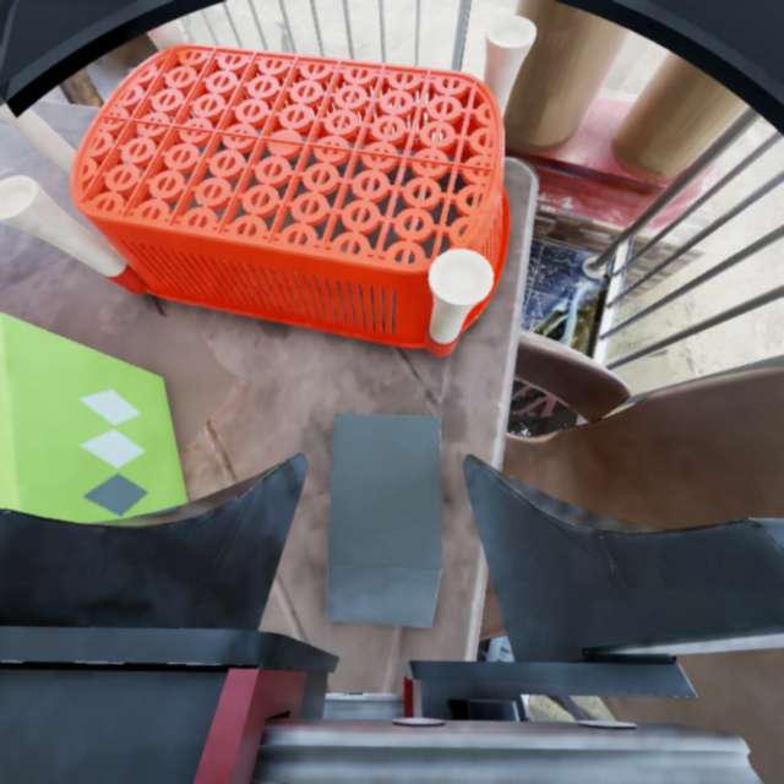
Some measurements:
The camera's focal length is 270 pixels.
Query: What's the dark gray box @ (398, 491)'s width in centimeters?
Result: 6.0 centimeters
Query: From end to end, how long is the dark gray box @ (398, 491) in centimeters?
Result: 13.1 centimeters
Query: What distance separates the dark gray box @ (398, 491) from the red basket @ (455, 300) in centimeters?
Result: 10.4 centimeters
